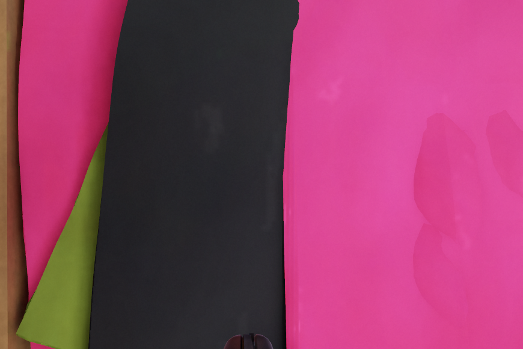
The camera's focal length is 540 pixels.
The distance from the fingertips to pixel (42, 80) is 6 in.
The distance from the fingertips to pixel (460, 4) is 6 in.
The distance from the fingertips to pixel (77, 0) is 7 in.
